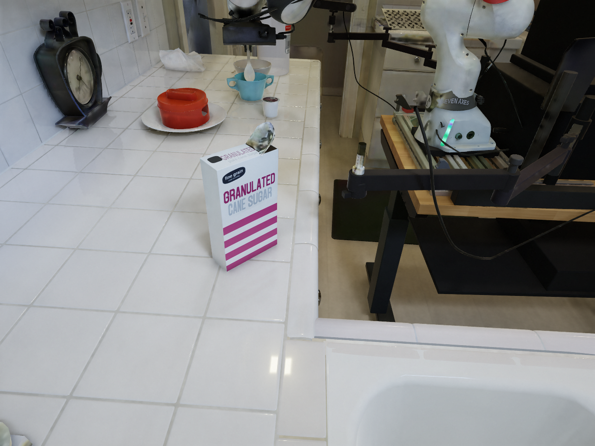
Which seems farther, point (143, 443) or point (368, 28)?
point (368, 28)

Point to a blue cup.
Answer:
(246,87)

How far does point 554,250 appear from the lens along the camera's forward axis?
1250 millimetres

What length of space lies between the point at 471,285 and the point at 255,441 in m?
1.069

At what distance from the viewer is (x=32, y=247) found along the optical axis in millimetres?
563

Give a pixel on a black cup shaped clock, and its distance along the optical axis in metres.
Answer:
[77, 61], 0.868 metres

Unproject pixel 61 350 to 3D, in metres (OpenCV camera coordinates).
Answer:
(-0.270, 0.146, 0.425)

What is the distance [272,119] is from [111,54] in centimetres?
53.8

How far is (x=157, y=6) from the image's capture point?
1402 millimetres

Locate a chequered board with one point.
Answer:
(402, 16)

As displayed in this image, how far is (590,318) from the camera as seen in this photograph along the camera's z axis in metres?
1.692

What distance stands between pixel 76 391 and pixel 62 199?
0.406 meters

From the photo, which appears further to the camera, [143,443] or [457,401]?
[457,401]

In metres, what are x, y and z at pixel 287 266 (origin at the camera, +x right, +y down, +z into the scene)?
(-0.014, 0.064, 0.550)

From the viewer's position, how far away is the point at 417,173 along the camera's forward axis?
522mm

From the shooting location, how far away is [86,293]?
49.5cm

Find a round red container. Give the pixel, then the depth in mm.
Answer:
(182, 99), 910 mm

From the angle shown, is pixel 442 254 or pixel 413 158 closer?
pixel 413 158

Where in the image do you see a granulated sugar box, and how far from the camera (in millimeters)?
[226, 174], 447 millimeters

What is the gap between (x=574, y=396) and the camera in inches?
16.14

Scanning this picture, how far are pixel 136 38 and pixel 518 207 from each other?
126.5 cm

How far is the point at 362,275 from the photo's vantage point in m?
1.862

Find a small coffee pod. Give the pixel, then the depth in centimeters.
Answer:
[267,104], 98.9 centimeters
